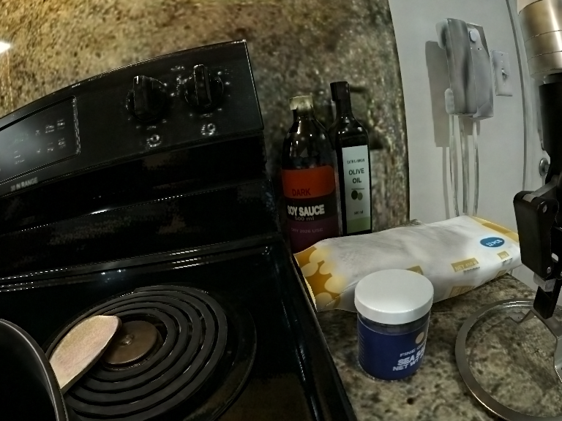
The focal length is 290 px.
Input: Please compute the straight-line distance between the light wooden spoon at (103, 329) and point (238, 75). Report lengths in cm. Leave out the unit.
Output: 32.9
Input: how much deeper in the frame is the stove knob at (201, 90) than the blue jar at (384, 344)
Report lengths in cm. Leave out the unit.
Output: 11.0
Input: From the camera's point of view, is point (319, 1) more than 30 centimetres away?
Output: Yes.
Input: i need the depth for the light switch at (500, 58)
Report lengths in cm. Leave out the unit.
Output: 51.2
